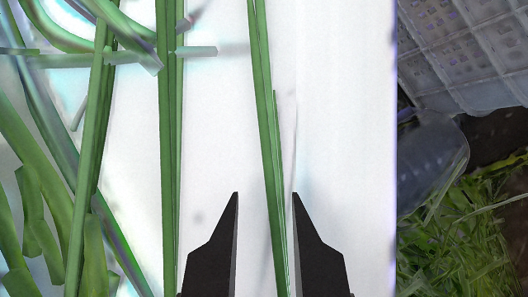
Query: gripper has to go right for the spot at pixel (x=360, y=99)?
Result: Yes.
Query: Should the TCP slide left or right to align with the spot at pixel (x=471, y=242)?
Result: right
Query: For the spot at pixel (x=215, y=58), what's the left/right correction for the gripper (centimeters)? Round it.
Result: left by 2
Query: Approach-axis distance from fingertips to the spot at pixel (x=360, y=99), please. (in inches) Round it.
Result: 1
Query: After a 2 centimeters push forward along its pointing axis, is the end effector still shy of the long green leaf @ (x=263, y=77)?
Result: Yes.
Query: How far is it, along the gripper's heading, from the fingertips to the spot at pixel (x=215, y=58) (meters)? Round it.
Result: 0.04
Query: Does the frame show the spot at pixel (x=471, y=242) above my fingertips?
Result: No.
